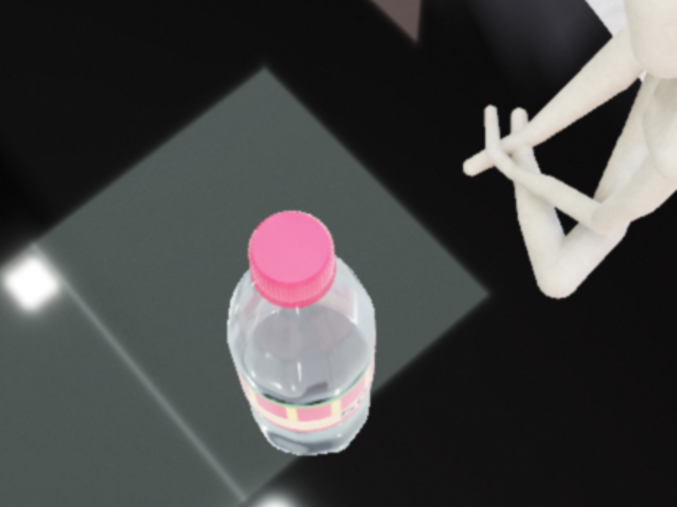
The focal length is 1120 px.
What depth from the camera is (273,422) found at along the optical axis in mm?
518

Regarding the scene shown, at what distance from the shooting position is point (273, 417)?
0.509m

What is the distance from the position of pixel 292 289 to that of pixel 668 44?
0.620 feet

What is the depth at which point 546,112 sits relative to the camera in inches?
25.22

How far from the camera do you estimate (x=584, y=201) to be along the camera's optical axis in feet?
1.939

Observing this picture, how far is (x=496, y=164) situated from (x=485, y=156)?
0.011 metres

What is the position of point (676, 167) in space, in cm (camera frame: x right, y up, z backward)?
(14.6, 3.7, -49.7)

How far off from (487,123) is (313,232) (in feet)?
0.949

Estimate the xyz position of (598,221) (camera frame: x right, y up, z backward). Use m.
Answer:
(0.130, 0.016, -0.573)

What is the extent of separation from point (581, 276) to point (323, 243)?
0.258 metres

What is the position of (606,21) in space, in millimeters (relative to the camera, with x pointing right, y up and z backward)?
(268, 232, -1148)

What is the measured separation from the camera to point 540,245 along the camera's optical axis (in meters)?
0.620

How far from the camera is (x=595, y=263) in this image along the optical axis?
2.023ft

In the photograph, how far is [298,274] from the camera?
39.1 centimetres

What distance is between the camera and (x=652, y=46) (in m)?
0.464

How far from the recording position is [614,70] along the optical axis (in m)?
0.619
